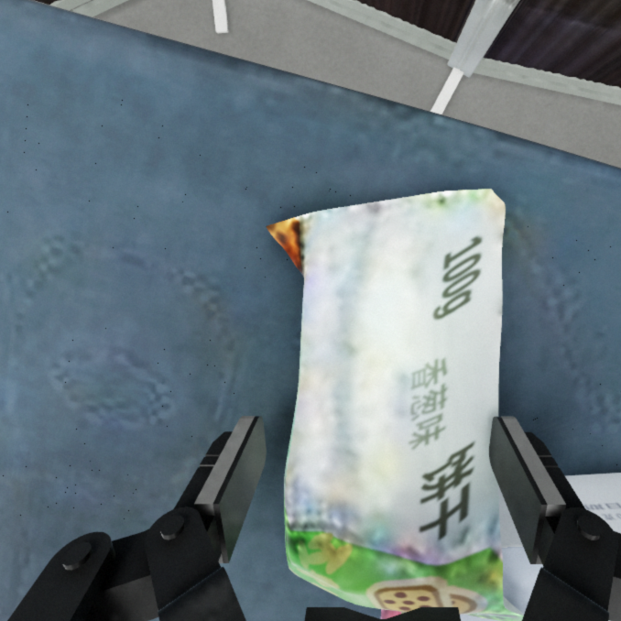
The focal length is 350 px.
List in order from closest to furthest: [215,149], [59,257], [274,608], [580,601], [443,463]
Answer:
[580,601] < [443,463] < [215,149] < [59,257] < [274,608]

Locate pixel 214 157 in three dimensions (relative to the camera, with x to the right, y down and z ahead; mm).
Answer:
(-41, -72, 162)

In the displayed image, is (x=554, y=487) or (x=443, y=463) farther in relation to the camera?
(x=443, y=463)

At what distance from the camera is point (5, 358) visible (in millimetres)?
207

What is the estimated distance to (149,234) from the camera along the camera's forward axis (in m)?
0.177

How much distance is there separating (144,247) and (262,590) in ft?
0.644

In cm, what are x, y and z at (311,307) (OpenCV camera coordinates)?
(0.3, -0.3, 14.2)

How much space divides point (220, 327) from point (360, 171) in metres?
0.102

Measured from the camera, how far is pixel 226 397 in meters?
0.192

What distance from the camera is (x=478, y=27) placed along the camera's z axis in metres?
0.545

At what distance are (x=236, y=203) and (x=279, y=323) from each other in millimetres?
60

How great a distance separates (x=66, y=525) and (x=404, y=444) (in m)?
0.199

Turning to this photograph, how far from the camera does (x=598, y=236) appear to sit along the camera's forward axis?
137 millimetres

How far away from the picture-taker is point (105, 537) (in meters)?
0.099

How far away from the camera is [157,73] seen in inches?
6.20

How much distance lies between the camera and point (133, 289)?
0.186 m

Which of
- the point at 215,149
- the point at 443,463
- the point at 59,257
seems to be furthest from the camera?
the point at 59,257

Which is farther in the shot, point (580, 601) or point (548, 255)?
point (548, 255)

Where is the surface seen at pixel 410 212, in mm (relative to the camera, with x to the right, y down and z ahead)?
(43, -41, 134)

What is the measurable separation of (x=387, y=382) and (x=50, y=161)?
181mm

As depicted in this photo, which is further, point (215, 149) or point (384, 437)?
point (215, 149)

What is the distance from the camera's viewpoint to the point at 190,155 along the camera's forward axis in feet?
0.538

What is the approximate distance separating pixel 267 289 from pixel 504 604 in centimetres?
16.3
